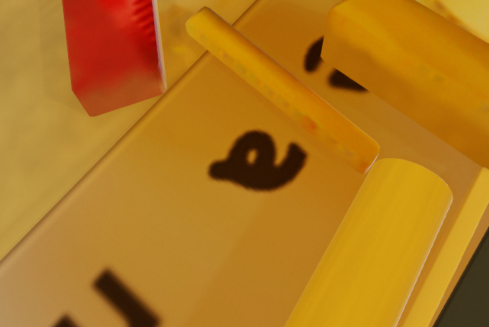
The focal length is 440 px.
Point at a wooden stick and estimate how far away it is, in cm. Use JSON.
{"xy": [330, 124], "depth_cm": 16.4}
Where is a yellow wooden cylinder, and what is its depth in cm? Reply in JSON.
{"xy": [371, 280], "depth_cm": 11.9}
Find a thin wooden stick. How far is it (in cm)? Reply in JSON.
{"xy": [427, 287], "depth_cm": 13.4}
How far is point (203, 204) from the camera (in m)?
0.16
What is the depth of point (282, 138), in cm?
17.2
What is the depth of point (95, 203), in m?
0.17
